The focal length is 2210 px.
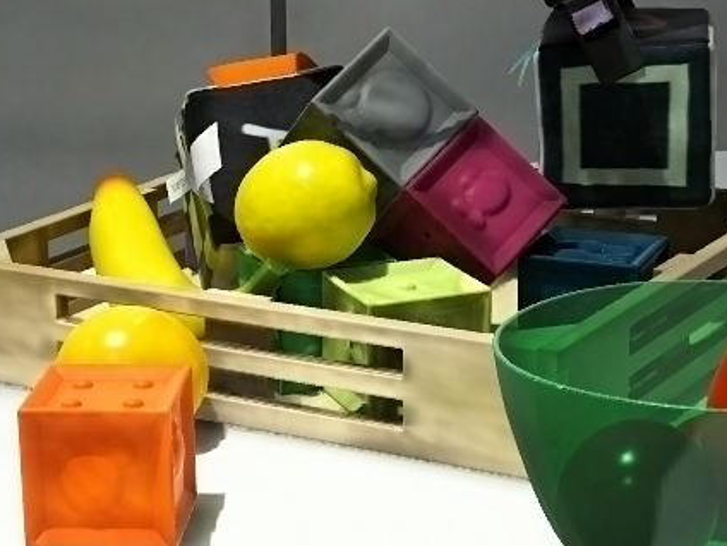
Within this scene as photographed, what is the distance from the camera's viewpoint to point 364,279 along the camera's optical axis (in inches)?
36.03

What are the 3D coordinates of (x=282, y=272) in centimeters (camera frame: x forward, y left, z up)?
(90.1, 3.3, 0.0)

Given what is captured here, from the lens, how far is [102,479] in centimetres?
76.9

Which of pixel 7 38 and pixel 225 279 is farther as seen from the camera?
pixel 7 38

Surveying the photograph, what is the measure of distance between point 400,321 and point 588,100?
0.18 metres

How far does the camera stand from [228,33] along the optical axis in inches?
65.75

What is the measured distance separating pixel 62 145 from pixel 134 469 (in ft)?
3.22

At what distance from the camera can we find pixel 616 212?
1.25m

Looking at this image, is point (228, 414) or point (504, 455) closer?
point (504, 455)

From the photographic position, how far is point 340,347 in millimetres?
913

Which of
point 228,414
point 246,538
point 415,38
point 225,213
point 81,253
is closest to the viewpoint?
point 246,538

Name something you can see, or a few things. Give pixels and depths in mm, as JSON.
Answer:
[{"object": "orange cube", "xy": [112, 443], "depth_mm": 766}, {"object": "yellow lemon", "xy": [319, 193], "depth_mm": 895}]

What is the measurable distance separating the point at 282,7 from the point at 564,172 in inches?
27.56

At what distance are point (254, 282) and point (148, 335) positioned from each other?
62 millimetres

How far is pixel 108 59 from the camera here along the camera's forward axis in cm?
169.7

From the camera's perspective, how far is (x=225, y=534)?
31.15 inches

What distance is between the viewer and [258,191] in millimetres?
904

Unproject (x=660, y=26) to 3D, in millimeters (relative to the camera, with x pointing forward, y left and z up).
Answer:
(1003, -135, 112)
